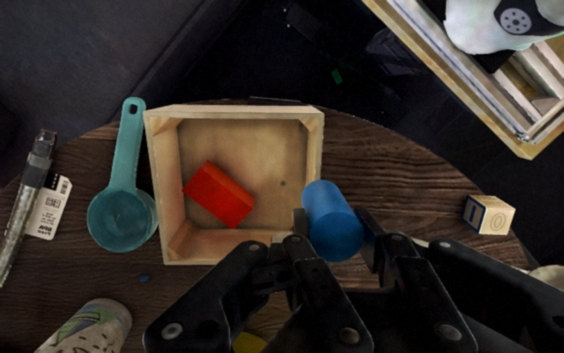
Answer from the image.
Input: quick q: the red block located at <216, 191> farther from cam than pixel <76, 289>? Write 1 for yes and 0 for no.
Output: 0
Input: quick q: pixel <322, 338> farther from cam than the small pale block located at <476, 208>? Write 1 for yes and 0 for no.
Output: 0
Input: quick q: pixel <434, 338> farther from cam than pixel <464, 187>? Write 1 for yes and 0 for no.
Output: 0
Input: quick q: pixel <429, 326> farther from cam than the blue measuring scoop located at <123, 206>? Write 1 for yes and 0 for no.
Output: 0
Input: quick q: pixel <90, 312> farther from cam than pixel <486, 11>? Write 1 for yes and 0 for no.
Output: 0
